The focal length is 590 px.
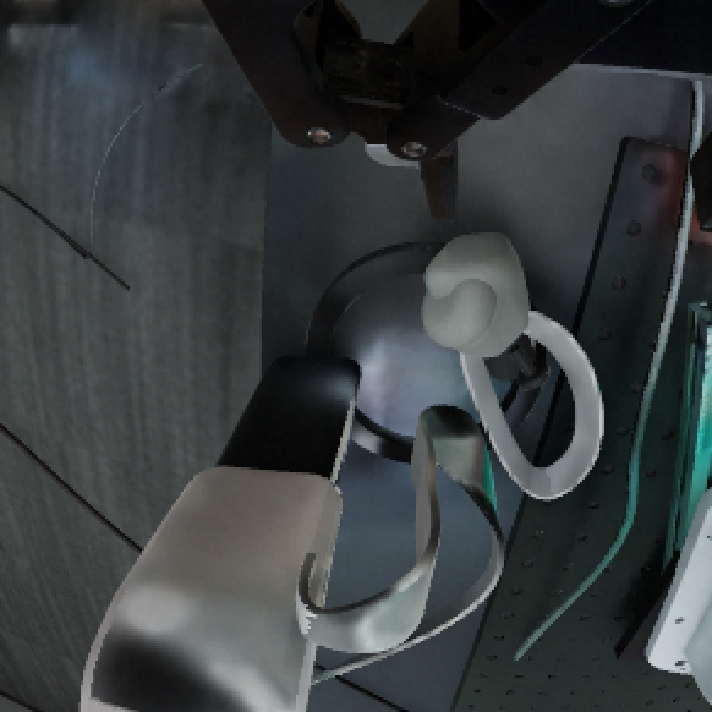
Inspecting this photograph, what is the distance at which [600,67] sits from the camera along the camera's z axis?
8.3cm

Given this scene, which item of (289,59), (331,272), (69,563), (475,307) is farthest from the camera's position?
(69,563)

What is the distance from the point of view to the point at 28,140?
103.9 centimetres

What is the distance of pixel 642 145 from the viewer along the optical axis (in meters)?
0.207

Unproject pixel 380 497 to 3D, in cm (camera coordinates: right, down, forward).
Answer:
(1.2, 7.8, 32.1)

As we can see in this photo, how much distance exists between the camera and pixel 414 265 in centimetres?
24.7

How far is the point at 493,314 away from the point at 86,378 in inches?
50.13

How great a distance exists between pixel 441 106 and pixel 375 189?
0.149m

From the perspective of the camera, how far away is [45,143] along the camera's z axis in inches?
40.76

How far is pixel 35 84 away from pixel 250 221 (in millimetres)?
545

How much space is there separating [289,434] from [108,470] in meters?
1.358

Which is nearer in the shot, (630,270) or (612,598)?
(630,270)

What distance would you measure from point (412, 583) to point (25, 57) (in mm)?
1248

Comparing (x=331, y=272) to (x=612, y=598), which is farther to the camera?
(x=612, y=598)

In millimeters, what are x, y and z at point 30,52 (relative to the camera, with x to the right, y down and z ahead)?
(-681, -560, 953)

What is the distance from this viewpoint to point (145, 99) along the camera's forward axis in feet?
3.171

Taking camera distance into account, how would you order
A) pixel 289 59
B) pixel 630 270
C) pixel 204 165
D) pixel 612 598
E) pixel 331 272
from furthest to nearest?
pixel 204 165, pixel 612 598, pixel 331 272, pixel 630 270, pixel 289 59

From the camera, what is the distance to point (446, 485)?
0.311 m

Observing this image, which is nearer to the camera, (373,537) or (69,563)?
(373,537)

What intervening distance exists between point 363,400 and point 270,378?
0.172ft

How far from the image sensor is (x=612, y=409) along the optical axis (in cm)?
26.6

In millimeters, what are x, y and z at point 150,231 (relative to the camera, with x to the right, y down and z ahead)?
(-404, -228, 1085)

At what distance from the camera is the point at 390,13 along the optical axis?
0.207 metres
